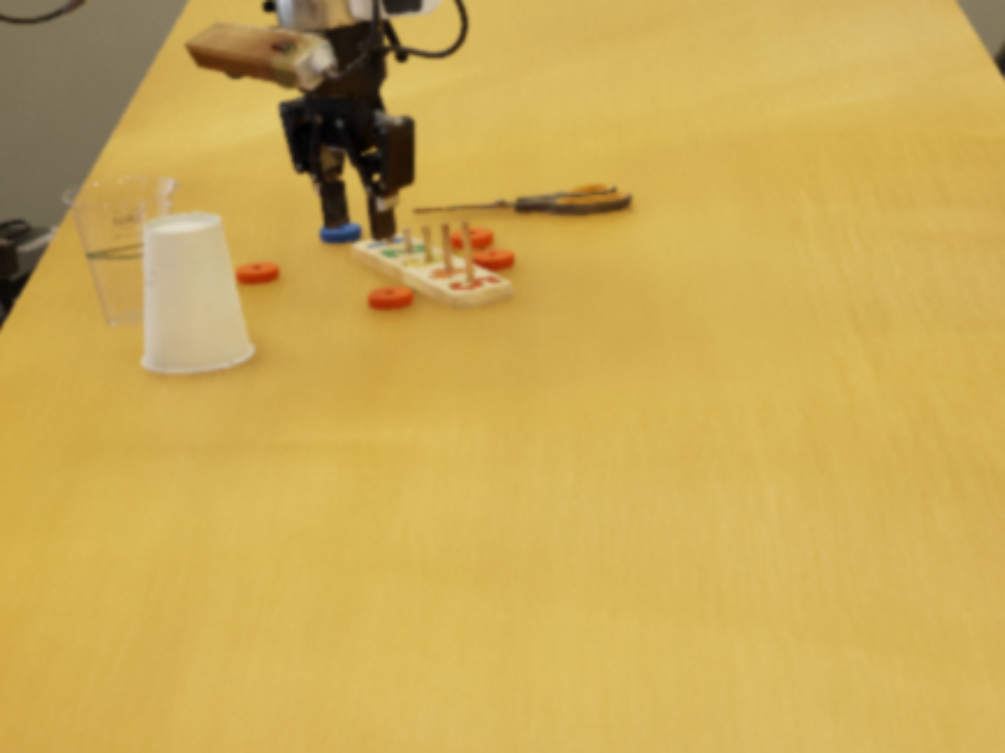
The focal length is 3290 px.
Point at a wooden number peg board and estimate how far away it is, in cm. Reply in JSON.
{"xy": [415, 258], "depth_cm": 275.9}
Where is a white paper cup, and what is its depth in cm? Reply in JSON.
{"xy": [184, 332], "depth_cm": 252.7}
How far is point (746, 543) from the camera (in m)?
2.078
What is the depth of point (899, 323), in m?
2.511
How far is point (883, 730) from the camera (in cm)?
178.3
